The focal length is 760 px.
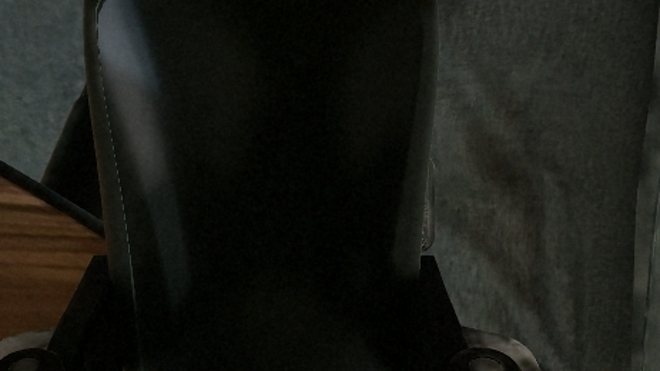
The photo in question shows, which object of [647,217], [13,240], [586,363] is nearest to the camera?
[13,240]

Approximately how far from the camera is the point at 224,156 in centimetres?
12.7

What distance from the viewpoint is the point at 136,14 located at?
0.120 metres

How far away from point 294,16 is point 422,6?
0.020m

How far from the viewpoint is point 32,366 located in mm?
120

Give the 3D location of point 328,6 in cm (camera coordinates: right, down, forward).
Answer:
(0.0, -2.8, 11.7)

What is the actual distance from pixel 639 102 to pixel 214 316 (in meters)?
0.667

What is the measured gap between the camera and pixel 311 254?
134 mm

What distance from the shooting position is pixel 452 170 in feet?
2.581

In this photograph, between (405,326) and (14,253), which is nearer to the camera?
(405,326)

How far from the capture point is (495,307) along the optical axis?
2.709ft

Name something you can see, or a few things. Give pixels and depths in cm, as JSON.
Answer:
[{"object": "black glasses case", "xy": [204, 84], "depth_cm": 12.2}]

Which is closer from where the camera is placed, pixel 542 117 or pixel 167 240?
pixel 167 240

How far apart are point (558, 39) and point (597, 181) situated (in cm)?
16.4

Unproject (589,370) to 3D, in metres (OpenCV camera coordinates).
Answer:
(0.286, 0.204, 0.858)

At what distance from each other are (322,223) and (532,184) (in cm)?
69.4

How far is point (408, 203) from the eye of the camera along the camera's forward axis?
0.135 metres

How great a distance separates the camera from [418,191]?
5.41 inches
